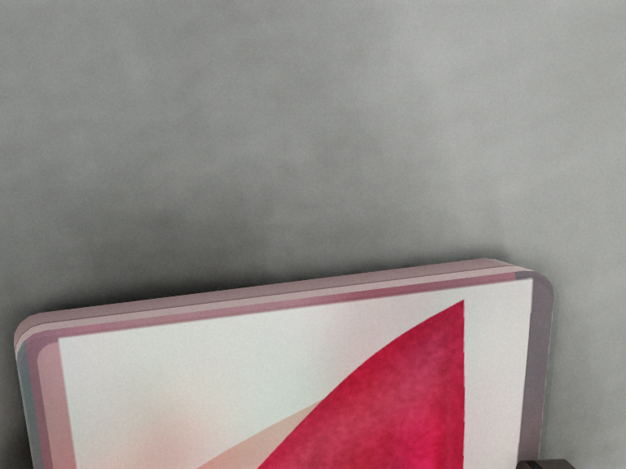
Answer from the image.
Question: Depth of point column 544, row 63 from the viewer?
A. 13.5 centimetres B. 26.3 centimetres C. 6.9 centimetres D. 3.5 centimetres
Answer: A. 13.5 centimetres

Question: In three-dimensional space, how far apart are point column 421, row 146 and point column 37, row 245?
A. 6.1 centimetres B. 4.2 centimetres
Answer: A. 6.1 centimetres

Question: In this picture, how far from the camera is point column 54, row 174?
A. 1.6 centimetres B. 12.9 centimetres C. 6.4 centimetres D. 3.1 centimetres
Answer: B. 12.9 centimetres

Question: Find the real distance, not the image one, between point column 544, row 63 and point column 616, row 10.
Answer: 1.3 centimetres

